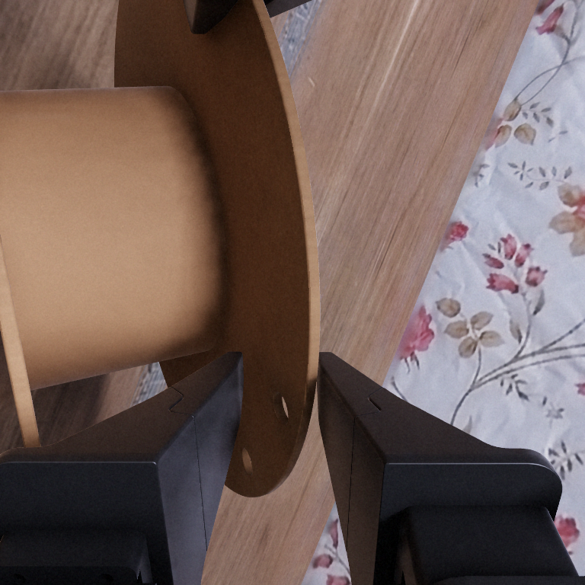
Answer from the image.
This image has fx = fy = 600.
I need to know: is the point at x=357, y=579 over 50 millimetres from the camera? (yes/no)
yes
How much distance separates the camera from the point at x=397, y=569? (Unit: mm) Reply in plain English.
In camera coordinates, the point at x=397, y=569 has a depth of 102 millimetres.
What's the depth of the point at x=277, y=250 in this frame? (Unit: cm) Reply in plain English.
Looking through the camera, the point at x=277, y=250 is about 14.7 centimetres away.
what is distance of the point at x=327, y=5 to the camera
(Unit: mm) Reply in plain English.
From the lens, the point at x=327, y=5 is about 395 millimetres away.
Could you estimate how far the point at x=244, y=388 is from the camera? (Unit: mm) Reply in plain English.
From the viewpoint of this photo, the point at x=244, y=388 is 187 millimetres away.
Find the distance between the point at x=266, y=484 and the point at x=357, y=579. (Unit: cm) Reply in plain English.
The distance of the point at x=266, y=484 from the point at x=357, y=579 is about 6.7 centimetres.
